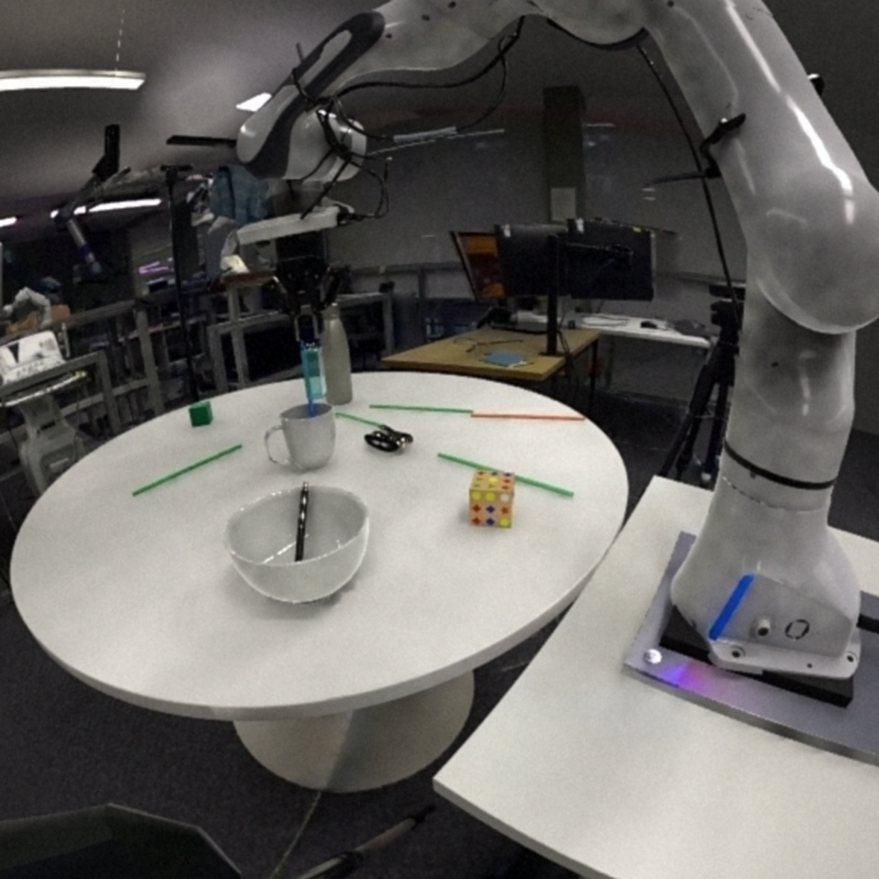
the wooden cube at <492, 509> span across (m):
0.054
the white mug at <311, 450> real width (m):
0.121
